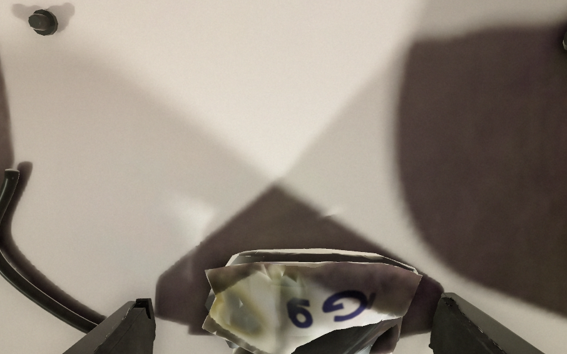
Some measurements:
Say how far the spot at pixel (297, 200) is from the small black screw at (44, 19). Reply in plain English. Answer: The distance is about 62 mm.
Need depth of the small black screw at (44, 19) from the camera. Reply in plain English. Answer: 83 mm, roughly.
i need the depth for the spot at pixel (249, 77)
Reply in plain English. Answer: 88 mm or so.
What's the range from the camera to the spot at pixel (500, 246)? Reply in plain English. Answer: 96 mm or so.
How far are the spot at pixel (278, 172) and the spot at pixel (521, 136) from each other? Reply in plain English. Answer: roughly 50 mm
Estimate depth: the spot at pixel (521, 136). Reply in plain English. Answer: Roughly 89 mm.
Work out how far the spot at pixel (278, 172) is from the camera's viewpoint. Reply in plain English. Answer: 94 mm, roughly.
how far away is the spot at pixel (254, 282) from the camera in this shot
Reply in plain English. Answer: It's 90 mm away.
